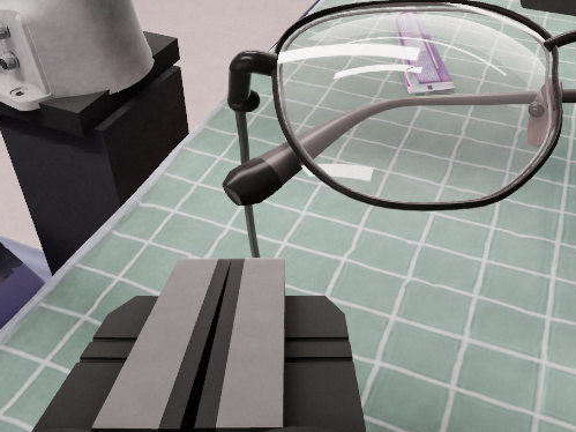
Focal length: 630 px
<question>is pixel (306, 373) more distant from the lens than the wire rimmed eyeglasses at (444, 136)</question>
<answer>No</answer>
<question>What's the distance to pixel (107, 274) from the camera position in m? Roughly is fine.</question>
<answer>0.46 metres</answer>
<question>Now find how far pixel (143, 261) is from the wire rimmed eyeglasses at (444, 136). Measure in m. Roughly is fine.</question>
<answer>0.39 metres</answer>
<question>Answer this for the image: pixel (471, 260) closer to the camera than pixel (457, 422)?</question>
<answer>No</answer>
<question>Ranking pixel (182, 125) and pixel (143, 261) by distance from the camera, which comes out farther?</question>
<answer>Pixel (182, 125)</answer>
